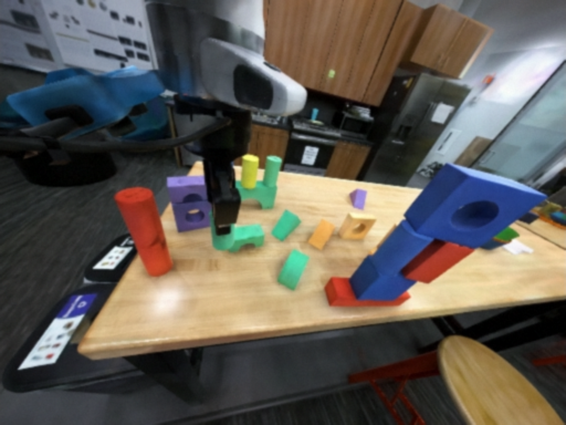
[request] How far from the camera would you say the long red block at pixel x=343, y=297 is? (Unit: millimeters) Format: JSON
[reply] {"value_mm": 282}
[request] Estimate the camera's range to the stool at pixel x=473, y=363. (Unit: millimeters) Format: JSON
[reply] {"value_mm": 558}
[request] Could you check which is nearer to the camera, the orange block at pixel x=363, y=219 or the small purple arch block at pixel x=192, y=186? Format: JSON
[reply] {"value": "small purple arch block"}
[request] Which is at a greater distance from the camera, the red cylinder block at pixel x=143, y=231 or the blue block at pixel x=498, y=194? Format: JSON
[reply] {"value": "red cylinder block"}
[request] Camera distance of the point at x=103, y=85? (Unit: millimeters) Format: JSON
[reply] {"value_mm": 95}
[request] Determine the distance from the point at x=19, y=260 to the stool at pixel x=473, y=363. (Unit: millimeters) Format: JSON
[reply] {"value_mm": 2474}
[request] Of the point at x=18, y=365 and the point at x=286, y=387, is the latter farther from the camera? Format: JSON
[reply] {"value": true}
